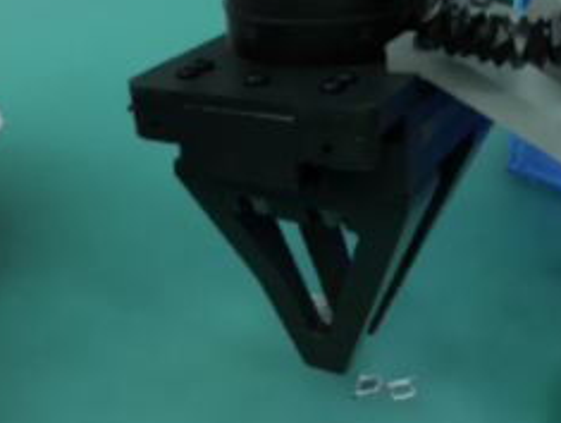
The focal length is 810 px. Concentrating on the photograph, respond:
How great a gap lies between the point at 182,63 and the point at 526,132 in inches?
3.32

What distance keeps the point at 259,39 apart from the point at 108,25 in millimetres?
607

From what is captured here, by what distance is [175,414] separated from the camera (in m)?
0.26

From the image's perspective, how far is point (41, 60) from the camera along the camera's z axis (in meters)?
0.68

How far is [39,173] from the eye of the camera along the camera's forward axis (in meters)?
0.46

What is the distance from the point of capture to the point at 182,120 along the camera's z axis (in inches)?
7.48

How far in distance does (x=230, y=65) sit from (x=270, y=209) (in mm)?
38

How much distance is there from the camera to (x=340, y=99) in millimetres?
174

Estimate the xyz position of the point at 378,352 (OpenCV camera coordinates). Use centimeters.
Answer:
(3.4, 5.0, 28.4)

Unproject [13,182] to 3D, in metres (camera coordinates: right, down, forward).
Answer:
(-0.150, -0.016, 0.454)

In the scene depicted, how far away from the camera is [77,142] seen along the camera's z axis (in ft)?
1.65

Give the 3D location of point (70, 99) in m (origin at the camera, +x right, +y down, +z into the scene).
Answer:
(-0.149, -0.079, 0.581)

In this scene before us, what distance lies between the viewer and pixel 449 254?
340 millimetres

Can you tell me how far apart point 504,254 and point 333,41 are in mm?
174

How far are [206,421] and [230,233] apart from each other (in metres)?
0.07

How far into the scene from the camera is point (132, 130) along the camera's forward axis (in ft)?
1.68

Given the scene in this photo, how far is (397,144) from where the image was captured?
0.598ft
